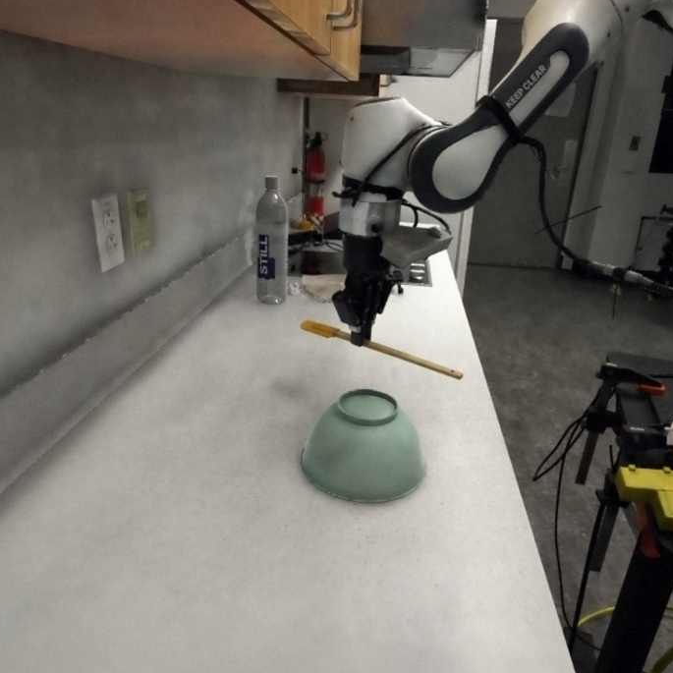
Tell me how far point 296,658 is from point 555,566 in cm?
150.8

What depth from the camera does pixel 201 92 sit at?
116.8 centimetres

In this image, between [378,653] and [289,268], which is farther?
[289,268]

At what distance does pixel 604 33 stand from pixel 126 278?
78.8cm

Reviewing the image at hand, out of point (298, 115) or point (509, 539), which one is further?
point (298, 115)

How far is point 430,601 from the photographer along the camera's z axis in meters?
0.505

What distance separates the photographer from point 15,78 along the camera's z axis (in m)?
0.619

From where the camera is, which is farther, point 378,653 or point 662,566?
point 662,566

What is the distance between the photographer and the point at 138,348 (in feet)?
3.104

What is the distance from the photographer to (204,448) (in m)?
0.718

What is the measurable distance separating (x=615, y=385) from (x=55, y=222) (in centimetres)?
94.7

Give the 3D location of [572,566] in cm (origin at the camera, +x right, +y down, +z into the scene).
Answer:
(75.1, 73.1, 168.7)

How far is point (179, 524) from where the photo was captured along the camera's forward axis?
0.586 metres

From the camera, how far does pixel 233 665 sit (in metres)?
0.441

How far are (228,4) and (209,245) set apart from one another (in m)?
0.945

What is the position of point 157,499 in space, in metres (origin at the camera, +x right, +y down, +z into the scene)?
(-0.207, 0.189, 0.622)

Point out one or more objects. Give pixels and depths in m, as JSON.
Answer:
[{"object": "fire extinguisher", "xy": [312, 185], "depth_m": 2.147}, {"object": "light green bowl", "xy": [348, 443], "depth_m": 0.631}, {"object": "wooden-handled utensil", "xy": [386, 350], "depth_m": 0.807}, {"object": "clear water bottle", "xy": [273, 293], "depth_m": 1.248}]

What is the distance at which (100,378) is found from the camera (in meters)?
0.833
